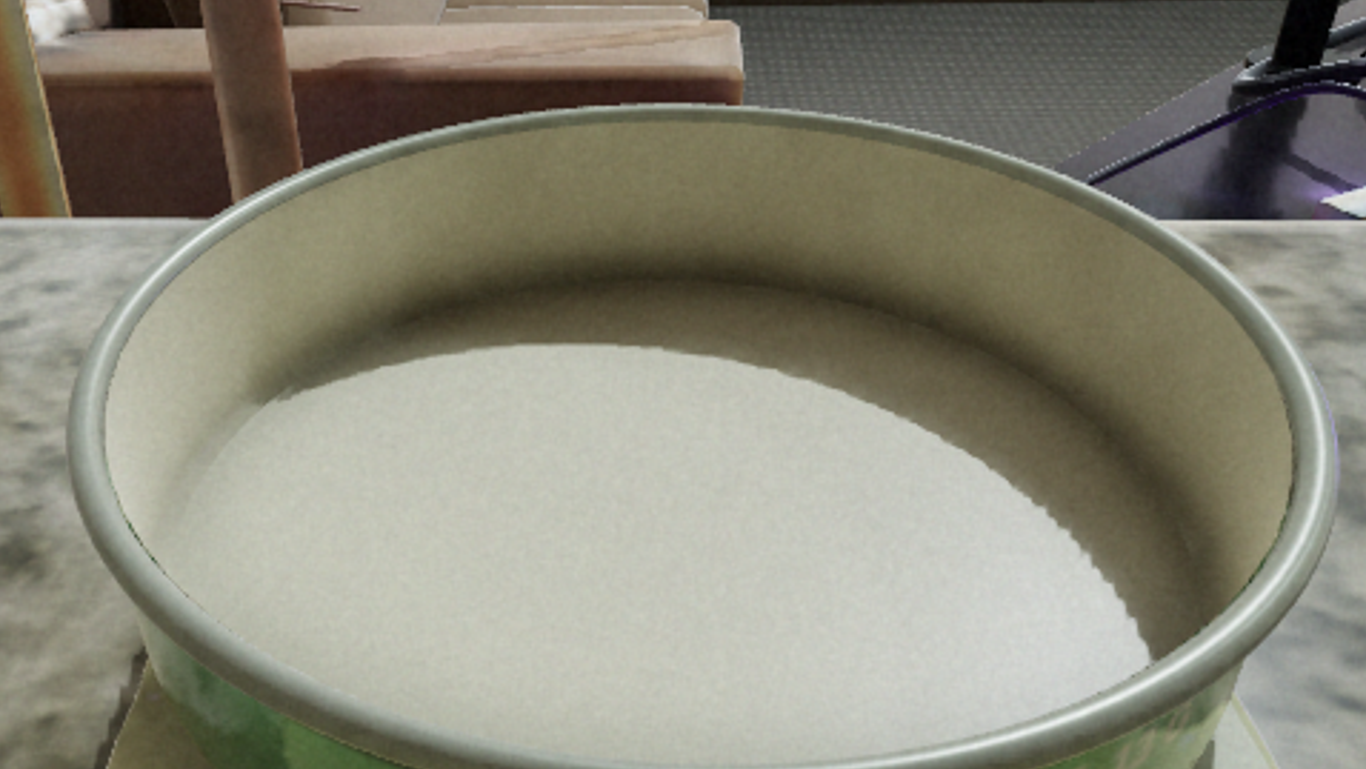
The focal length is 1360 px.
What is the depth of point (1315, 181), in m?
0.70
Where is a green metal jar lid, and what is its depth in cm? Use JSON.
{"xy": [518, 418], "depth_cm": 10.4}
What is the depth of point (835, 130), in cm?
11.0
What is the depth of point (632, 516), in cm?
9.3
